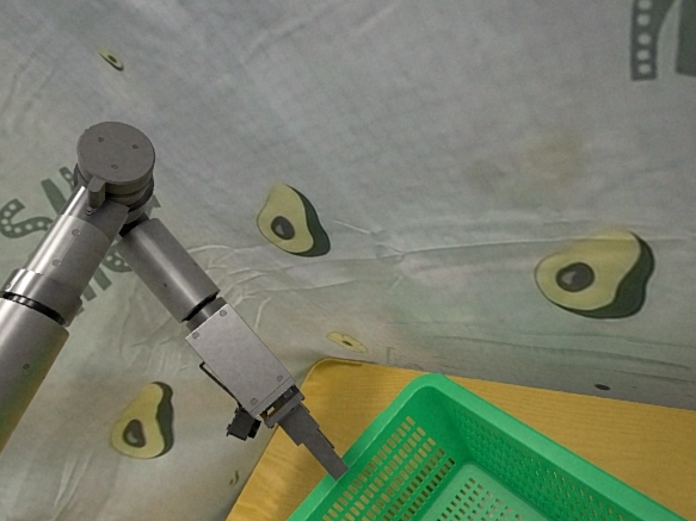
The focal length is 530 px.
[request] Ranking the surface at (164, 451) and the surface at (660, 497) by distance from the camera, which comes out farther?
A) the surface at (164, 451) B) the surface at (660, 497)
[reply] A)
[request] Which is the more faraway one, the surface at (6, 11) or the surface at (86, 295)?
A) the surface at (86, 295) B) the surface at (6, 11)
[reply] A)
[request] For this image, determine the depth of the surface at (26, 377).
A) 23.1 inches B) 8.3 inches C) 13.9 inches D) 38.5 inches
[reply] C)
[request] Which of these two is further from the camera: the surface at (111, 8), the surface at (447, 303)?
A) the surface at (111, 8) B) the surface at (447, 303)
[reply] B)
